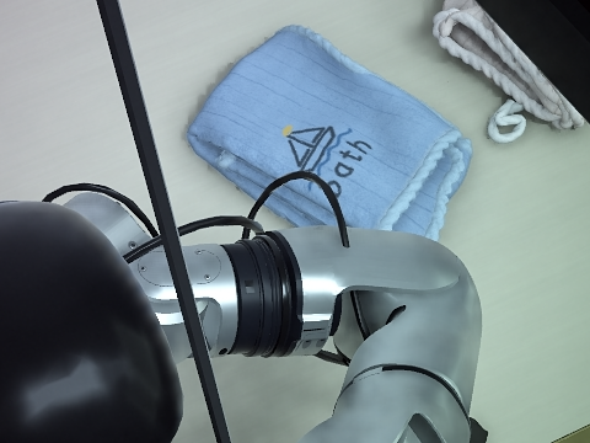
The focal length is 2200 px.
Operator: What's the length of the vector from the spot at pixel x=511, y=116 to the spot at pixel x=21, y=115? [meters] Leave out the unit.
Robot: 0.34
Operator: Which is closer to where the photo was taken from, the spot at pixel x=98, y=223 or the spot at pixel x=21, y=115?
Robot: spot at pixel x=98, y=223
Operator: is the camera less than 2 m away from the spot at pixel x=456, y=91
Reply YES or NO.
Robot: YES
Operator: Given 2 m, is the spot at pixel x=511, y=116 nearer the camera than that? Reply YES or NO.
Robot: YES
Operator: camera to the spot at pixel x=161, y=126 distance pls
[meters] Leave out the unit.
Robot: 1.50
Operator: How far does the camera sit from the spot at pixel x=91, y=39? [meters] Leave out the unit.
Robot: 1.55
